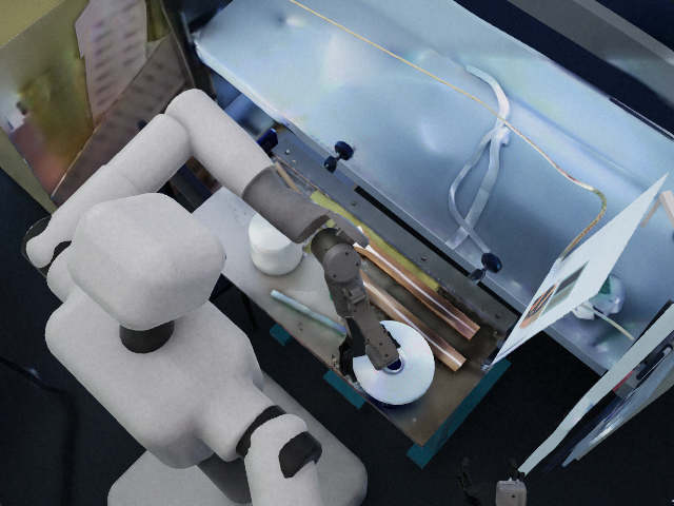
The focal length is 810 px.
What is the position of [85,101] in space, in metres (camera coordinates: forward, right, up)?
(2.225, -0.687, 0.413)

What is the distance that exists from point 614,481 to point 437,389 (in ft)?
3.379

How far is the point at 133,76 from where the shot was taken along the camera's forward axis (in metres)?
2.271

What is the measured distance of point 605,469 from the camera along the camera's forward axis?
7.480 ft

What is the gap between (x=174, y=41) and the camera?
230.5cm

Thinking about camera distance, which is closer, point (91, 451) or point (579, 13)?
point (579, 13)

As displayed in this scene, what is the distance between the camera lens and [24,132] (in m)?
2.117

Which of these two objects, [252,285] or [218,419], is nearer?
[218,419]

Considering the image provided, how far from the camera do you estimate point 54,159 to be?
227.5 cm

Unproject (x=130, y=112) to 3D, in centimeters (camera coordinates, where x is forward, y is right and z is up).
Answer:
(232.7, -59.2, 40.2)

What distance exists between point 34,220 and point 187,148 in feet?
5.146

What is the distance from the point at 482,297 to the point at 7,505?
5.001 ft

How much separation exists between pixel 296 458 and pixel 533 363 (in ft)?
5.004

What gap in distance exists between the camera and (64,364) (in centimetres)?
110.1

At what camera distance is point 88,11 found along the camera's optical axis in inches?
79.25

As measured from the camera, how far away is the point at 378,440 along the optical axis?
7.644ft
